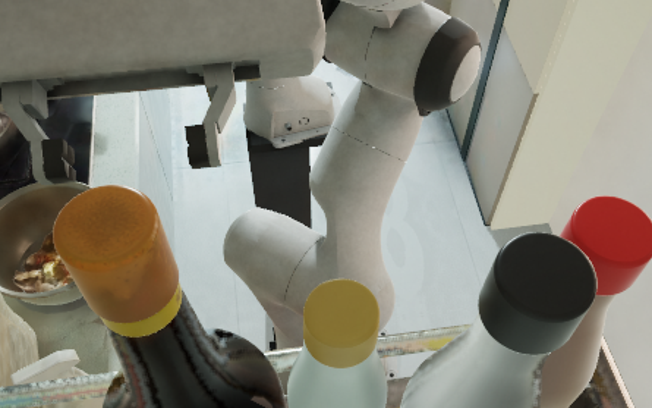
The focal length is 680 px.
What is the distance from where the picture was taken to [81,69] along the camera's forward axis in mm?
320

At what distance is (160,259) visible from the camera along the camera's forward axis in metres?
0.22

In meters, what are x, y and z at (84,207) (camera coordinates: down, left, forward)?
(0.001, 0.075, 0.214)

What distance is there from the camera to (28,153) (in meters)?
1.48

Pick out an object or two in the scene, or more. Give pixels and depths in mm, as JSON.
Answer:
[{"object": "pale gold-capped bottle", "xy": [333, 398], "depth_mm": 262}, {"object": "orange-brown capped bottle", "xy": [98, 238], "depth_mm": 207}]

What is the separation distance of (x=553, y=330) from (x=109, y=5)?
0.25 meters

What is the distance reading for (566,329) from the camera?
7.28 inches

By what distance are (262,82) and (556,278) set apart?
124.9cm

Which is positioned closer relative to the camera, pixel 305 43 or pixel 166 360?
pixel 166 360

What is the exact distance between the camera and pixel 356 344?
0.750 feet

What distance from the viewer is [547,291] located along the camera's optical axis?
0.18m

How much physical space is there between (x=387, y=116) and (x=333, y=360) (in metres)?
0.63

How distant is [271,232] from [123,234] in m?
0.69

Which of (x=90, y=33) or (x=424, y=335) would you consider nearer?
(x=90, y=33)

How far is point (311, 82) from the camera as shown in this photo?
58.25 inches

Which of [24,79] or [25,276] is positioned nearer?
[24,79]

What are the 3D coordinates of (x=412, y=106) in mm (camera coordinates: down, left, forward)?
(-119, -107, 833)

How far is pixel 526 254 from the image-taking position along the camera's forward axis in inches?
7.50
